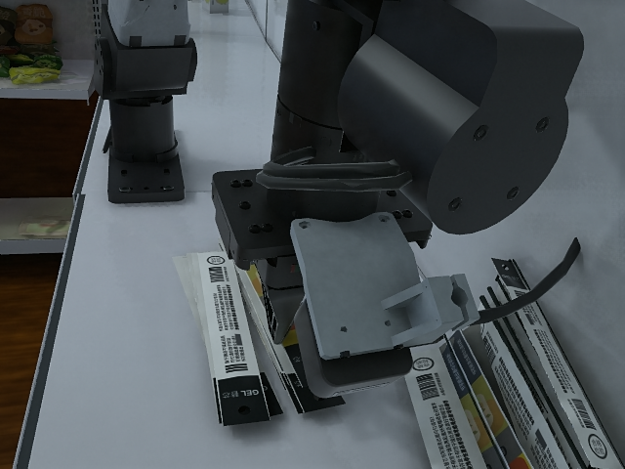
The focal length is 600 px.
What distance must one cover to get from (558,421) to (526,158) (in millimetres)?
149

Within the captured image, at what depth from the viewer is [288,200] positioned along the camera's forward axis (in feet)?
0.926

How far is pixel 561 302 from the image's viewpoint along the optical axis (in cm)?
32.4

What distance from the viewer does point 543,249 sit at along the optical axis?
0.337 m

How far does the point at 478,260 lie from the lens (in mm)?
408

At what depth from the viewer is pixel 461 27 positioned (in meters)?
0.175

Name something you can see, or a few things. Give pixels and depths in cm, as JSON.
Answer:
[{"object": "orange-brown snack bag", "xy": [43, 32], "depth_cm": 199.7}, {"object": "white refill packet", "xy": [235, 374], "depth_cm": 35.5}]

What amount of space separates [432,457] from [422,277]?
0.679ft

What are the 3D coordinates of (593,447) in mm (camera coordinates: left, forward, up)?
(-119, 253, -90)

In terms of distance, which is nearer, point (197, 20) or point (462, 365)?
point (462, 365)

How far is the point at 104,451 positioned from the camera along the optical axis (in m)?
0.313

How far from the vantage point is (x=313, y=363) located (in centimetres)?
24.9

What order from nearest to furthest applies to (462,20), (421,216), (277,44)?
(462,20)
(421,216)
(277,44)

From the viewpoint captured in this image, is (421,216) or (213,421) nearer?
(421,216)

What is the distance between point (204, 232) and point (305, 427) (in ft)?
0.752

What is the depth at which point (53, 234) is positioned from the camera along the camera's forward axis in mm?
2118

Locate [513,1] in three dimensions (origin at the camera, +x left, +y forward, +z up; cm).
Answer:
(-6.4, 19.2, 7.5)

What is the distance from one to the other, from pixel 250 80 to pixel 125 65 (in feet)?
1.388
